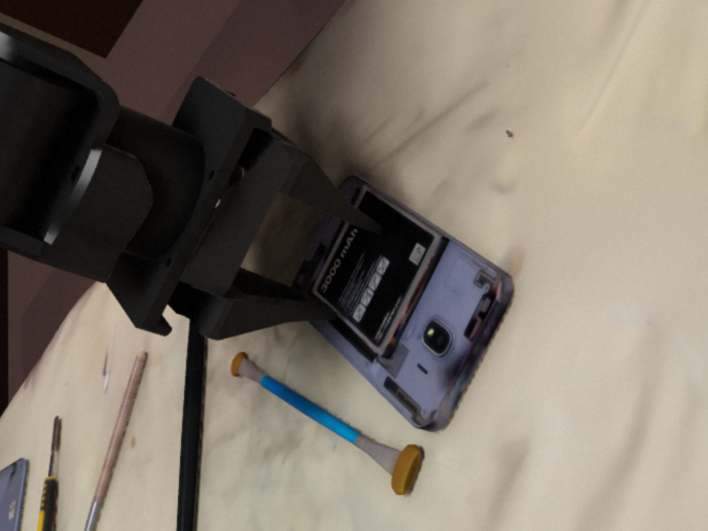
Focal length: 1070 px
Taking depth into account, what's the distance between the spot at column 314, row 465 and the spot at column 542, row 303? 159 mm
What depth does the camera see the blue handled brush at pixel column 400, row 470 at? 466 mm
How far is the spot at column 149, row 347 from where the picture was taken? 721 mm
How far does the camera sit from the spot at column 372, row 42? 609 mm
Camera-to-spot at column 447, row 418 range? 460 mm
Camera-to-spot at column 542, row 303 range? 439 mm
